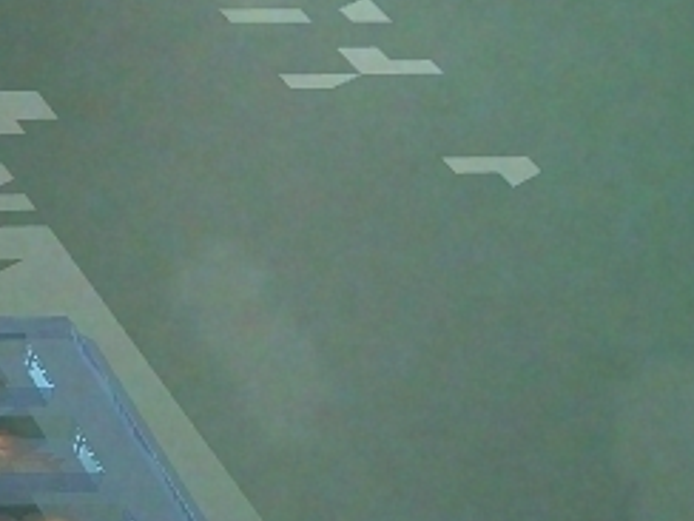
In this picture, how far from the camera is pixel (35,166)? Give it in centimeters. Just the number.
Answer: 117.0
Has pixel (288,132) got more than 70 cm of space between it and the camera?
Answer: Yep
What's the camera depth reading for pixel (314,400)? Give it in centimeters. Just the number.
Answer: 105.1
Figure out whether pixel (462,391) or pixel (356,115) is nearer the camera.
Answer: pixel (462,391)
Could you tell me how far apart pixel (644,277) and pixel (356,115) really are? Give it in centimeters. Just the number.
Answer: 11.2
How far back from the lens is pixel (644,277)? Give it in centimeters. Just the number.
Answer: 113.7
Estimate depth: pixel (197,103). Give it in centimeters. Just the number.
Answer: 122.2
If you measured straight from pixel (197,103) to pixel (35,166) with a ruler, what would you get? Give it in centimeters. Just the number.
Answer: 6.4
